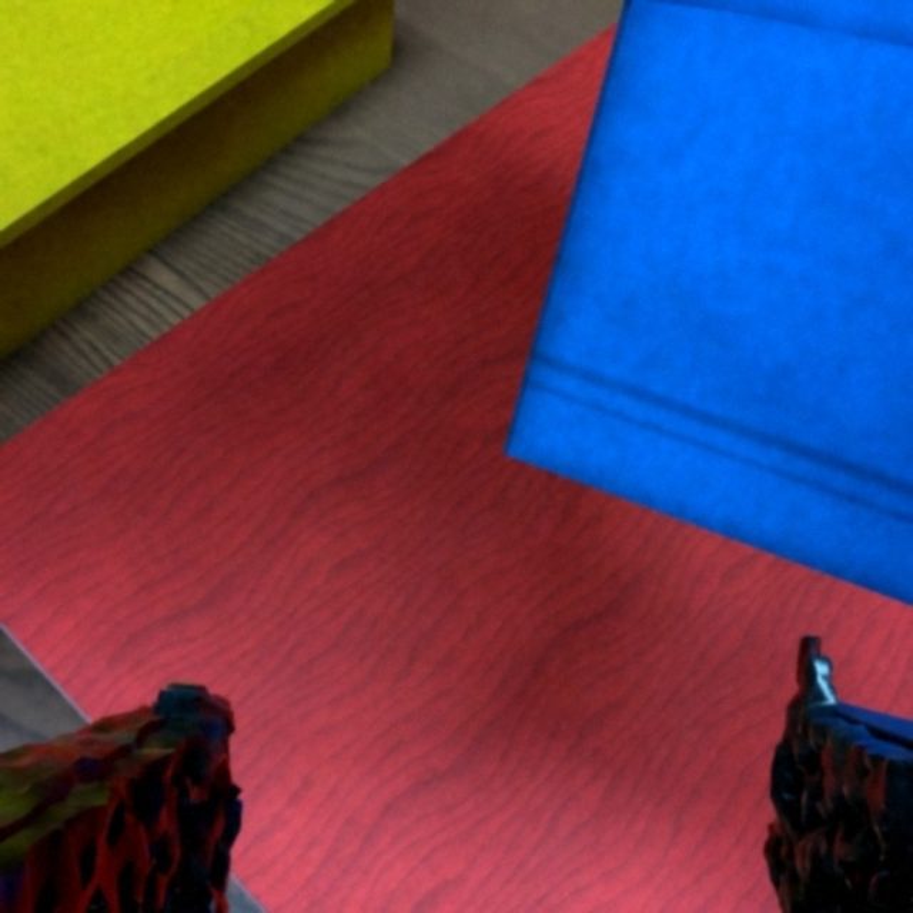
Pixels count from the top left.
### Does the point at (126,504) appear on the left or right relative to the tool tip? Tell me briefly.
Hmm, left.

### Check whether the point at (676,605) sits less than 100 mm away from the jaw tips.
No

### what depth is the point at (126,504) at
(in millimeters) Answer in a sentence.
The point at (126,504) sits about 307 mm away.

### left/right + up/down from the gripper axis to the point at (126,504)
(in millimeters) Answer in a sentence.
Move 101 mm left and 42 mm down.

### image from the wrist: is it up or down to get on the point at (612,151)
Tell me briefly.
Up, as the camera sees it.

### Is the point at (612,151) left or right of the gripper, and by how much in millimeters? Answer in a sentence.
My estimate is 13 mm right.

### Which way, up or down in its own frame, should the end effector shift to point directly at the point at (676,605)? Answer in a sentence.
You'd move down.

